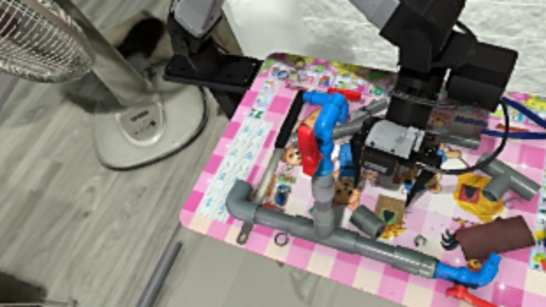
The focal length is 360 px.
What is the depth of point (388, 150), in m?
0.408
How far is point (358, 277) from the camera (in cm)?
51.6
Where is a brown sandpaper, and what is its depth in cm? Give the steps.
Position in the image: (516, 233)
Opposite edges: (460, 245), (530, 229)
Apparent span = √((530 − 460)² + (245 − 229)²) = 72 px
Physical span ≈ 9.8 cm
Distance = focal length × physical span ÷ apparent span = 360 × 9.8 ÷ 72 = 49.0 cm
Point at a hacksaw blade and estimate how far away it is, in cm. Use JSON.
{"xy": [273, 161], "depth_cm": 62.3}
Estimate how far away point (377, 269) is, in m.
0.517
